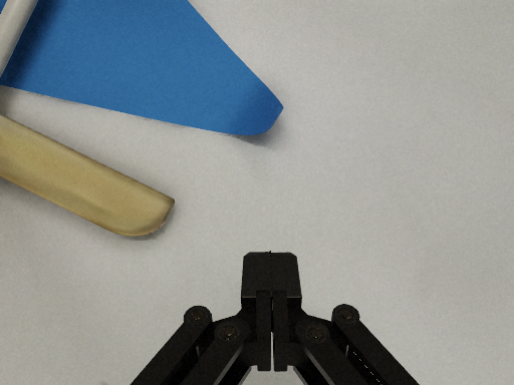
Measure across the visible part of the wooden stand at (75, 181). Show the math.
Physical size ≈ 3.0 cm
Edge pixels: (63, 207), (88, 156)
Size in pixels = √((88 − 63)² + (207 − 156)²) = 57 px
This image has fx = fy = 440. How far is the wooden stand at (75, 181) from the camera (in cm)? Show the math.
Distance from the camera = focal length × physical size / size in pixels = 440 × 3.0 / 57 = 23.2 cm
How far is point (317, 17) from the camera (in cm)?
24.6
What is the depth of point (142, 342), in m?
0.25
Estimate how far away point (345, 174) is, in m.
0.25
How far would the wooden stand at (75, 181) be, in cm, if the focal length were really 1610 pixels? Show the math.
Distance from the camera = focal length × physical size / size in pixels = 1610 × 3.0 / 57 = 84.7 cm
